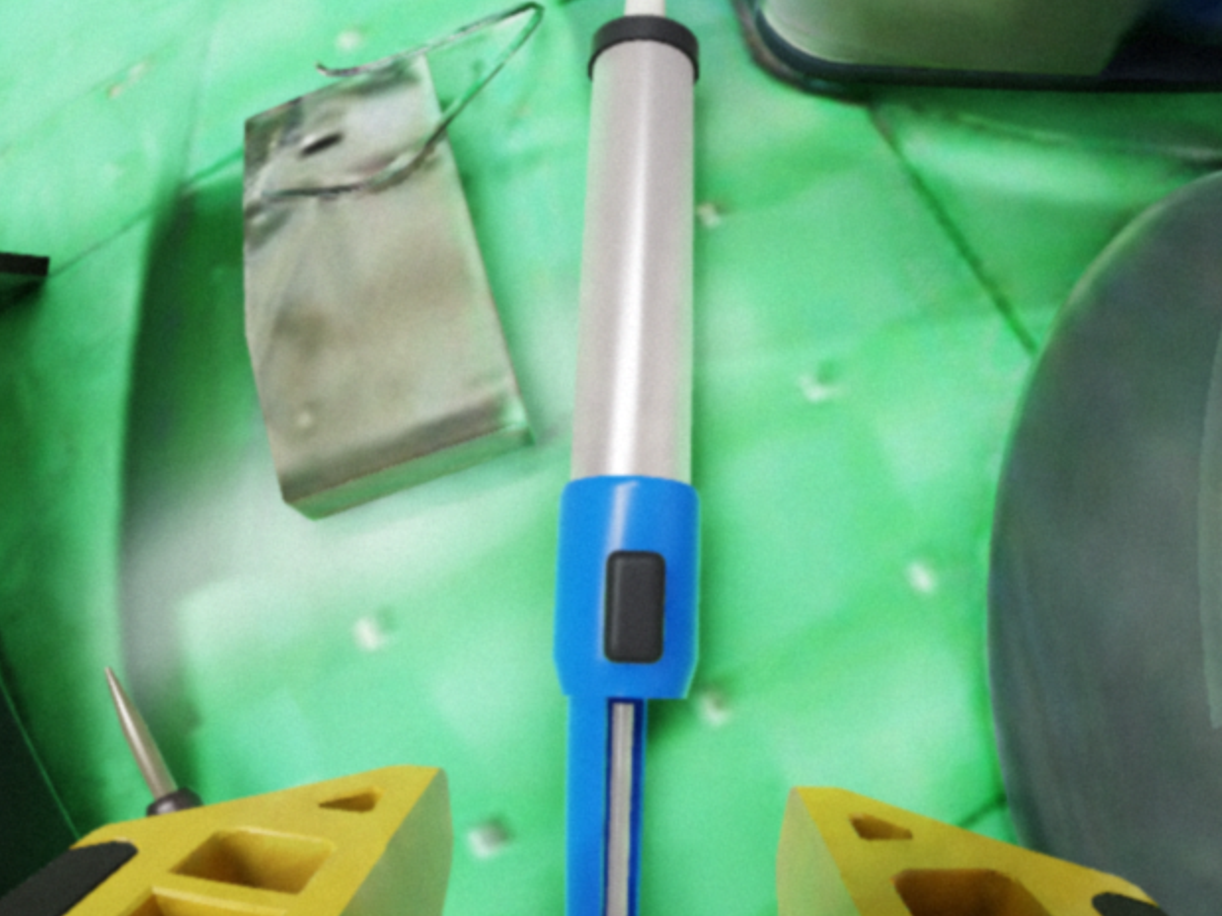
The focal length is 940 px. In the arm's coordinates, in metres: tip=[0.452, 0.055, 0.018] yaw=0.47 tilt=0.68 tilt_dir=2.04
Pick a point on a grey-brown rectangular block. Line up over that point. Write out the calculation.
Grey-brown rectangular block: pixel (427, 366)
Spot straight below the gripper: (615, 778)
Offset right in the image ≈ -0.036 m
Offset up in the image ≈ 0.066 m
Image right, in the arm's axes = (cos(yaw), sin(yaw)) = (cos(0.47), sin(0.47)) = (0.892, 0.453)
Image up, in the arm's axes = (-sin(yaw), cos(yaw)) = (-0.453, 0.892)
Move = offset right * image right + offset up * image up = -0.036 * (0.892, 0.453) + 0.066 * (-0.453, 0.892) = (-0.062, 0.043) m
Goal = tip + move = (0.452, 0.055) + (-0.062, 0.043) = (0.390, 0.098) m
Distance to move = sqrt((-0.062)^2 + 0.043^2) = 0.075 m
Already lined up (within 0.02 m)? 0.075 >= 0.02, so no
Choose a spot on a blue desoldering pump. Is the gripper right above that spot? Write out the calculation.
Blue desoldering pump: pixel (634, 524)
Spot straight below the gripper: (615, 778)
Offset right in the image ≈ 0.001 m
Offset up in the image ≈ 0.040 m
Image right, in the arm's axes = (cos(yaw), sin(yaw)) = (cos(0.47), sin(0.47)) = (0.892, 0.453)
Image up, in the arm's axes = (-sin(yaw), cos(yaw)) = (-0.453, 0.892)
Move = offset right * image right + offset up * image up = 0.001 * (0.892, 0.453) + 0.040 * (-0.453, 0.892) = (-0.017, 0.036) m
Goal = tip + move = (0.452, 0.055) + (-0.017, 0.036) = (0.435, 0.091) m
Distance to move = sqrt((-0.017)^2 + 0.036^2) = 0.040 m
Lined up (within 0.02 m)? 0.040 >= 0.02, so no
